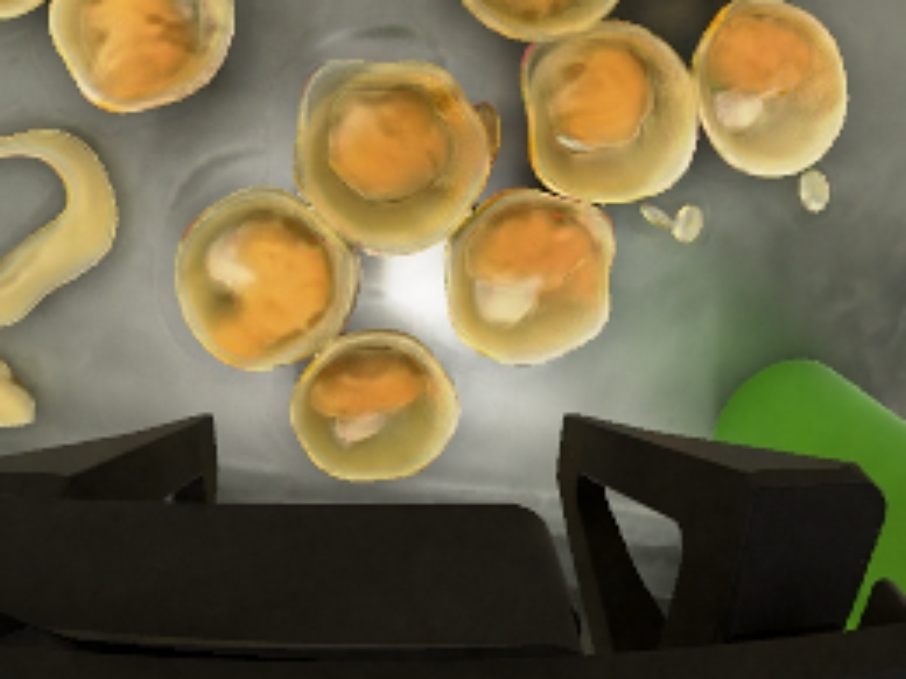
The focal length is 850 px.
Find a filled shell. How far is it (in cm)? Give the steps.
Pixel: (554, 274)
Opposite edges: (529, 189), (529, 363)
Apparent size = 363 - 189 = 174 px
Physical size ≈ 5.3 cm
Depth = focal length · physical size / apparent size = 850 · 5.3 / 174 = 25.9 cm
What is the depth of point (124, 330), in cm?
27.2
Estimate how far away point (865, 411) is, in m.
0.23
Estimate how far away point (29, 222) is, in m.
0.26
